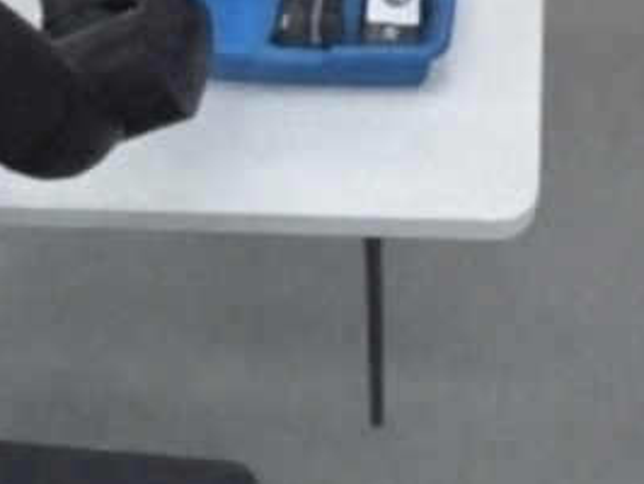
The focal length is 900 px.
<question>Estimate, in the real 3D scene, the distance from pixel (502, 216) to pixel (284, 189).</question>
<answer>0.7 feet.</answer>
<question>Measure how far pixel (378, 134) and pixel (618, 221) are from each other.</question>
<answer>3.1 feet.</answer>
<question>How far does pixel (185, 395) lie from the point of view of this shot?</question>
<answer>5.4 feet.</answer>
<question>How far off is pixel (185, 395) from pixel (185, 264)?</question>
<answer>0.9 feet.</answer>
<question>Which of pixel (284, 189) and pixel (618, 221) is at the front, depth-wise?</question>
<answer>Pixel (284, 189).</answer>
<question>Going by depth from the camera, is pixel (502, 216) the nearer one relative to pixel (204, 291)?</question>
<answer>Yes.</answer>
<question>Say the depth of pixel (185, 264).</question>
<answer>5.9 feet.</answer>
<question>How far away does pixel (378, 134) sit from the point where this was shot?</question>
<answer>3.2 feet.</answer>
